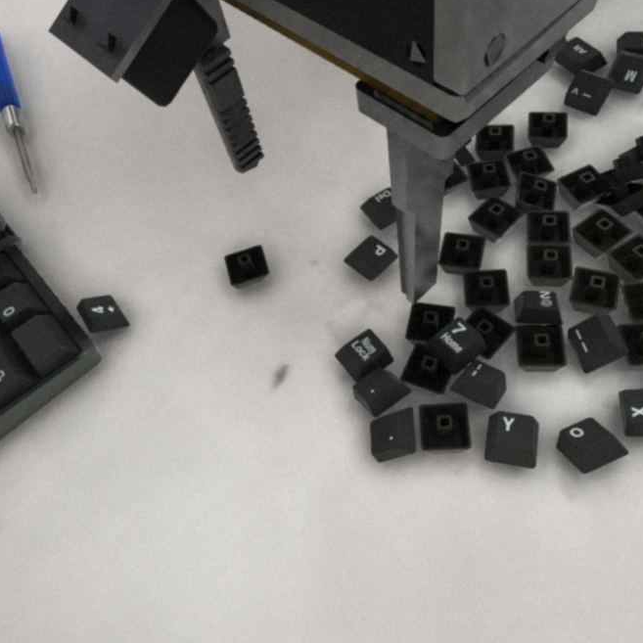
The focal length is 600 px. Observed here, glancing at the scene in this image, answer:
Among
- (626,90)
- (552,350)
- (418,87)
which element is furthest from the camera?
(626,90)

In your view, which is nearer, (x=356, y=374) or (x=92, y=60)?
(x=92, y=60)

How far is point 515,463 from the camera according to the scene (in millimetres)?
214

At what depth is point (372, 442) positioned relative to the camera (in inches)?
8.84

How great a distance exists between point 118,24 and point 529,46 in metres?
0.086

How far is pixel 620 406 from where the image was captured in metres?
0.219

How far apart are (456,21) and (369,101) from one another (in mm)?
38

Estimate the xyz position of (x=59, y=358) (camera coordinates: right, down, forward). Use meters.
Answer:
(-0.112, 0.016, 0.260)

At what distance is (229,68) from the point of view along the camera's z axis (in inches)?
8.88

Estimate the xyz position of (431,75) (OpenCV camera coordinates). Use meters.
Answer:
(0.019, -0.042, 0.104)

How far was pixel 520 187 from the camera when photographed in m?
0.277

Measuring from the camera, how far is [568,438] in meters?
0.211

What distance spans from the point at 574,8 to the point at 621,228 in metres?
0.167

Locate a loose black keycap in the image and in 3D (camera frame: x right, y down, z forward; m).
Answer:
(370, 260), at (0.022, -0.027, 0.263)

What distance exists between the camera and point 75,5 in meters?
0.140

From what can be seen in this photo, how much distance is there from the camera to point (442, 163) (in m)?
0.165

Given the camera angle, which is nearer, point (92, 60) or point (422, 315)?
point (92, 60)

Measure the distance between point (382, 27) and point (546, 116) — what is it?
0.214 meters
